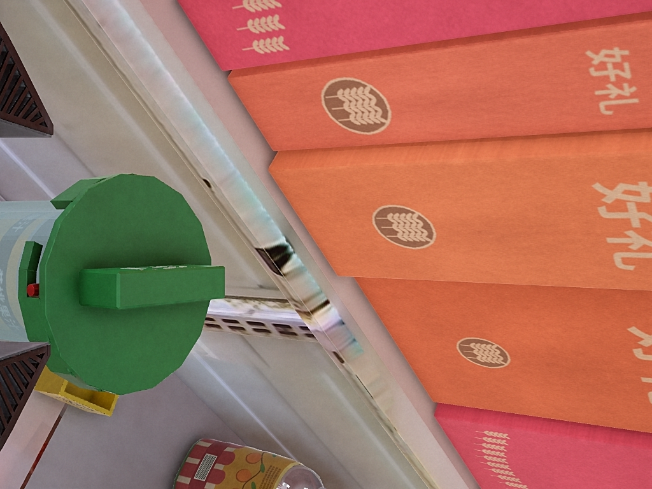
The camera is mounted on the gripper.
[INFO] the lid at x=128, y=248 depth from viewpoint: 31.8 centimeters
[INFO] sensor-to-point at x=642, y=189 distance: 44.5 centimeters
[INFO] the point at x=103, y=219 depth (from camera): 30.7 centimeters
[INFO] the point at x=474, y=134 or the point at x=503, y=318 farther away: the point at x=503, y=318
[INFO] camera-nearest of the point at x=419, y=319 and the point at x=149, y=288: the point at x=149, y=288
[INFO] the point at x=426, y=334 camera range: 70.0 centimeters
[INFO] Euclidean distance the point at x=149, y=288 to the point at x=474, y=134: 25.8 centimeters
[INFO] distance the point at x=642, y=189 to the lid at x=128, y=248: 29.3 centimeters
